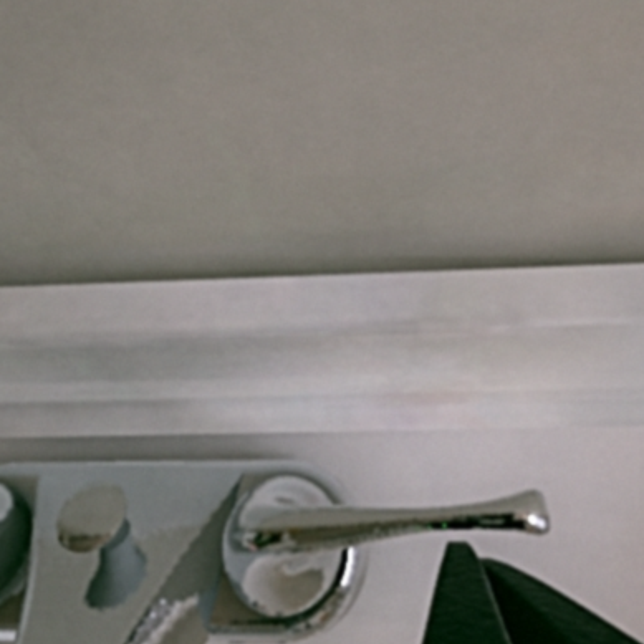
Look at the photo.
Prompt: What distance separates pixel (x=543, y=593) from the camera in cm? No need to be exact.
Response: It's roughly 12 cm from the lens.

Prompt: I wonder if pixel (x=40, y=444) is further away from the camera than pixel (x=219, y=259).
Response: Yes

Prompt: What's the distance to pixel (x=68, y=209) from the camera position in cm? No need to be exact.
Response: Approximately 15 cm.

